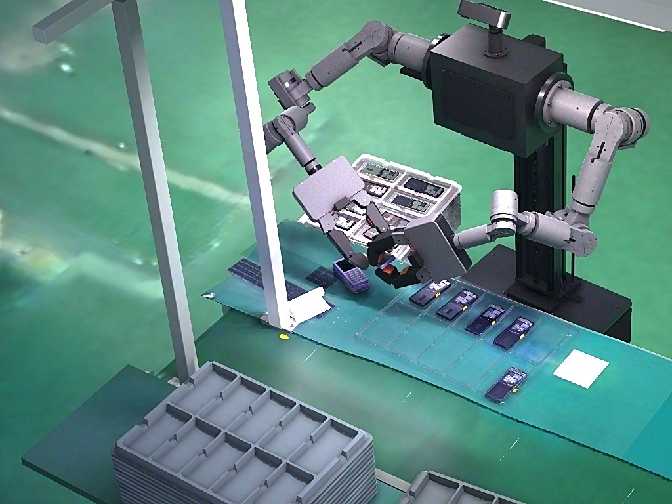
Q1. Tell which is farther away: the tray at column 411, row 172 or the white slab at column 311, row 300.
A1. tray

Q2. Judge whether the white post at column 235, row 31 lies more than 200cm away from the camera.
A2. yes

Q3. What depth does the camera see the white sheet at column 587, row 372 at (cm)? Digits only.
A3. 418

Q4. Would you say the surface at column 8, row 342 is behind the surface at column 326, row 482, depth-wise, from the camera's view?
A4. yes

